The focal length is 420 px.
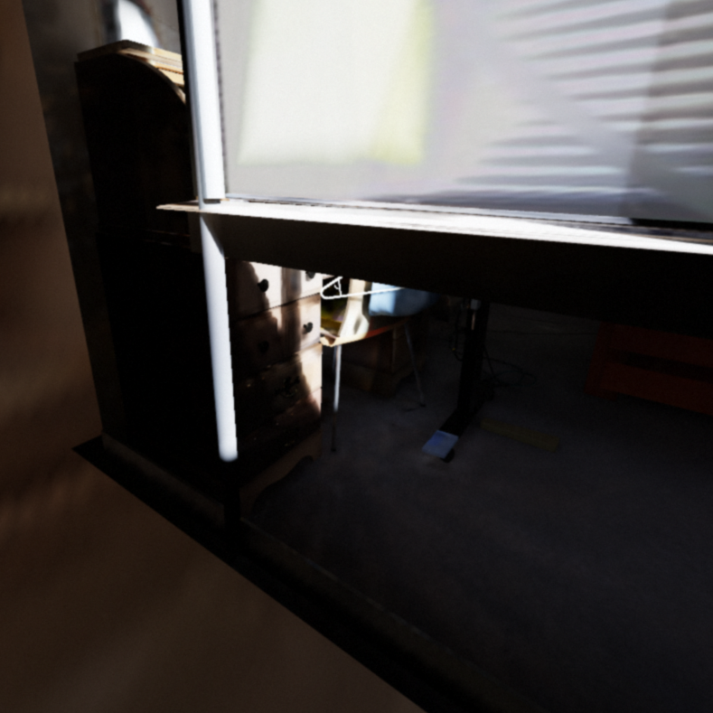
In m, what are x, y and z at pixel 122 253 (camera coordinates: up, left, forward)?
(0.282, 0.641, 1.079)

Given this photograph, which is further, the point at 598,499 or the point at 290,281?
the point at 598,499

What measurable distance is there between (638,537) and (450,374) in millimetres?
1033

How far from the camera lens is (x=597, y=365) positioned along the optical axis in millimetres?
1923

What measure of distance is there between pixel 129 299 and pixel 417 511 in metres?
1.026

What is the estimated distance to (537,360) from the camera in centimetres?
234.5

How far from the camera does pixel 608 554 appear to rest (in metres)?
1.161

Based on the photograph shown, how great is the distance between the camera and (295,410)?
49.08 inches

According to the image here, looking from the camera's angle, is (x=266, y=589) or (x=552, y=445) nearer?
(x=266, y=589)

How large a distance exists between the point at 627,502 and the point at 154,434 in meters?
1.465

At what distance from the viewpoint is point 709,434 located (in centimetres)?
173.3

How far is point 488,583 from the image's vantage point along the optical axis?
1.057 metres

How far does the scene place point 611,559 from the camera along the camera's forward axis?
114.6cm

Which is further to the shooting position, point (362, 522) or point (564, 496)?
point (564, 496)

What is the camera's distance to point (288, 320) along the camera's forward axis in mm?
1115

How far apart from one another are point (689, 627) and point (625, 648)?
17.7cm

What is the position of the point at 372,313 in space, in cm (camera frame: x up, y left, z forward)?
(13.8, -4.4, 128.1)
